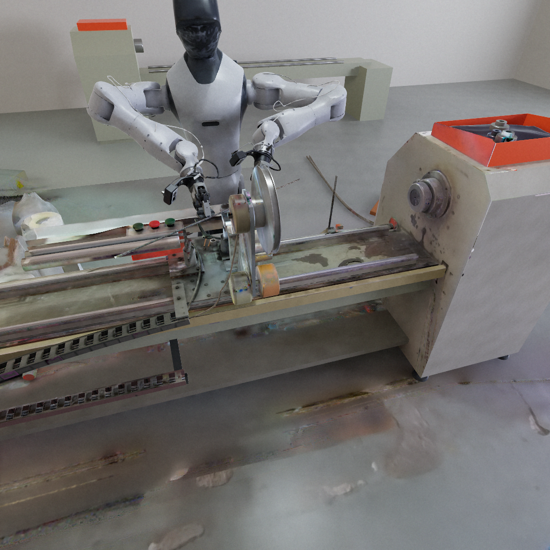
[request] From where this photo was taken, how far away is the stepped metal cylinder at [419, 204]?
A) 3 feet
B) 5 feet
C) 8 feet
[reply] B) 5 feet
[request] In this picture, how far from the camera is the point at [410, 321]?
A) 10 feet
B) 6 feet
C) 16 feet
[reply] B) 6 feet
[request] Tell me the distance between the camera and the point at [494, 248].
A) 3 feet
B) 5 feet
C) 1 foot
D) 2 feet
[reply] B) 5 feet
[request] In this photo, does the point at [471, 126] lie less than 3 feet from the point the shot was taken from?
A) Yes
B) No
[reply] B) No
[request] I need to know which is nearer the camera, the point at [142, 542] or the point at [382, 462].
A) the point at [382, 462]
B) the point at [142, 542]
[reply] B) the point at [142, 542]
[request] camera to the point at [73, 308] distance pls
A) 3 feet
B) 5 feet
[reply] B) 5 feet
